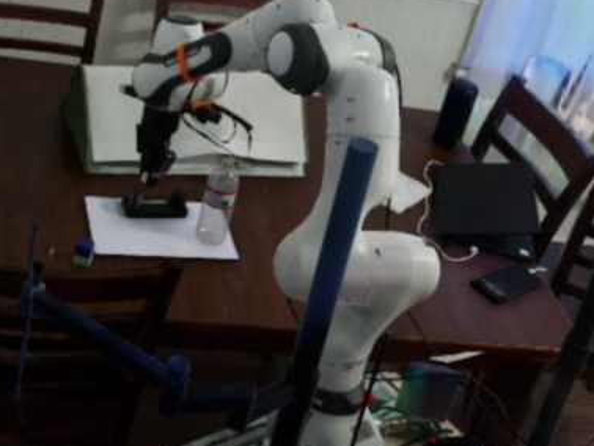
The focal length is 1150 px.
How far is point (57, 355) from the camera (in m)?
2.07
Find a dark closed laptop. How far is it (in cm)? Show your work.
Position in the image: (473, 206)
Endpoints: (438, 213), (537, 211)
Size in the image = sqrt((537 - 438)^2 + (213 - 211)^2) = 99 px
Real size: about 22.3 cm
Distance from the camera = focal length * real size / size in the image = 1150 * 22.3 / 99 = 259.0 cm
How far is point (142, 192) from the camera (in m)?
2.41
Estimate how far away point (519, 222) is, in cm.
259.4
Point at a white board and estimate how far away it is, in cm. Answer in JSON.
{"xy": [135, 226], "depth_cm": 237.8}
